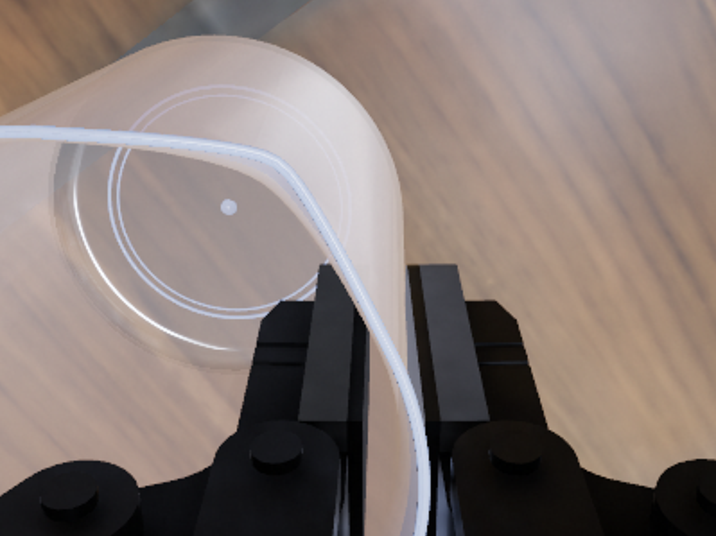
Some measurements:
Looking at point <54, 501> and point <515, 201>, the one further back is point <515, 201>.
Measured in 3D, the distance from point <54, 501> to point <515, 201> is 227 millimeters.
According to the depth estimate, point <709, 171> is 295 millimeters from the camera.
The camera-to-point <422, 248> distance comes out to 305 millimeters.
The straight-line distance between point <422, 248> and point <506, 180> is 33 millimeters.
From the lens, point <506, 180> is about 295 millimeters away.
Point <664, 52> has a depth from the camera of 278 millimeters.
